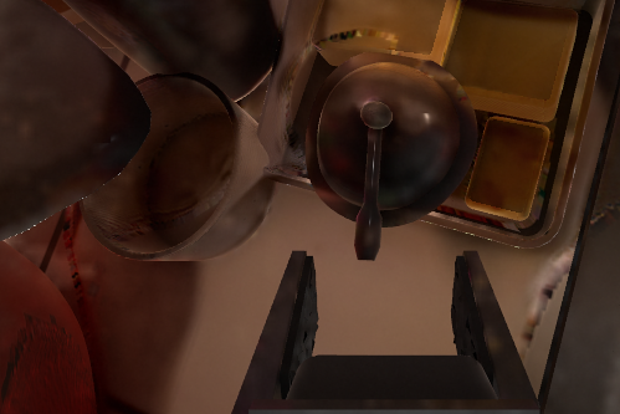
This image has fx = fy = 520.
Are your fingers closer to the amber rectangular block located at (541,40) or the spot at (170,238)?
the amber rectangular block located at (541,40)
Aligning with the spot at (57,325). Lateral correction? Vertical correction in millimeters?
127 mm left, 44 mm down
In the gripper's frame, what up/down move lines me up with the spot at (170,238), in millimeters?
33 mm down
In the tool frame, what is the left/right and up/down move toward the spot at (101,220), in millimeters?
116 mm left, 13 mm down
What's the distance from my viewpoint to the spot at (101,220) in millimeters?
about 211 mm
